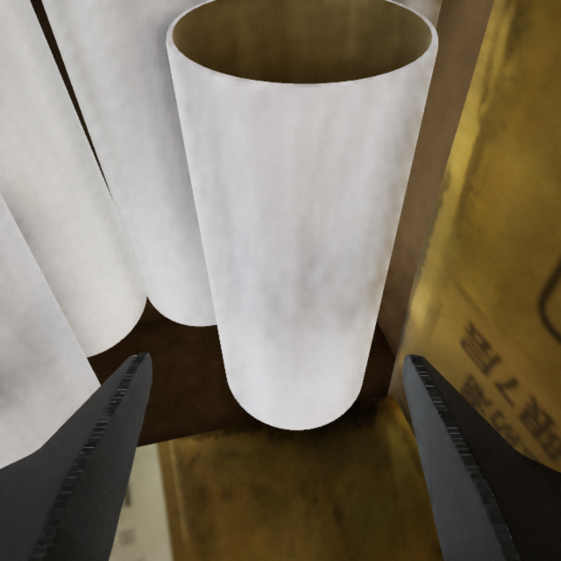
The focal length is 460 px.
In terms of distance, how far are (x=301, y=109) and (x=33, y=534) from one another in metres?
0.062

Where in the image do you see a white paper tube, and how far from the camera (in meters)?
[278,152], 0.068 meters

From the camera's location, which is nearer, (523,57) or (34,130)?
(523,57)

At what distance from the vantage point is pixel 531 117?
7.6 cm

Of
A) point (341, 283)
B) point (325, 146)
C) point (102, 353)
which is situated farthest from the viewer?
point (102, 353)

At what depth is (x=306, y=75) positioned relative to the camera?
101 millimetres

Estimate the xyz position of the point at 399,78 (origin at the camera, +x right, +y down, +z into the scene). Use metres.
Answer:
(0.016, -0.028, 0.063)

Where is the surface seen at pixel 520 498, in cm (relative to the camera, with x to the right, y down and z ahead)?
(3.0, 2.7, 5.8)

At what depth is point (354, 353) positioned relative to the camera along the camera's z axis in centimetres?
11.3

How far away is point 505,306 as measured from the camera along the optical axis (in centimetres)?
9.3

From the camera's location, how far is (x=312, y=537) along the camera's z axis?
0.136 meters

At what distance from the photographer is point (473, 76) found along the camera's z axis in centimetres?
8.6

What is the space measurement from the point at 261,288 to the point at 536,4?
0.209 ft

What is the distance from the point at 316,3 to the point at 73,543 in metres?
0.099

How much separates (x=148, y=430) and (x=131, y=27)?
14.6 centimetres

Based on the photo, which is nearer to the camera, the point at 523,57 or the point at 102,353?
the point at 523,57

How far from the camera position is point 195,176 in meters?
0.083

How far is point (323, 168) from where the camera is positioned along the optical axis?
6.9 cm
